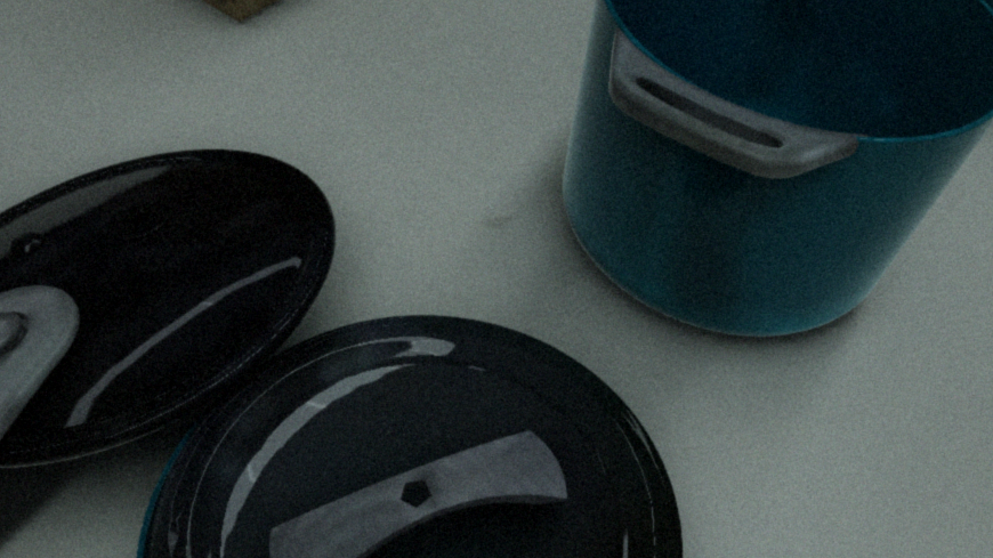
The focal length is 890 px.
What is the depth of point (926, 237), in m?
0.313
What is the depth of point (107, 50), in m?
0.320
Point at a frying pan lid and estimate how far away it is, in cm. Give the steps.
Location: (478, 554)
Opposite edges: (149, 546), (682, 546)
Apparent size = 682 - 149 = 533 px
Physical size ≈ 11.0 cm
Distance = focal length · physical size / apparent size = 890 · 11.0 / 533 = 18.4 cm
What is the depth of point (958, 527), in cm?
24.4
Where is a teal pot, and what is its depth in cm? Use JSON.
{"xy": [736, 147], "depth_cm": 19.4}
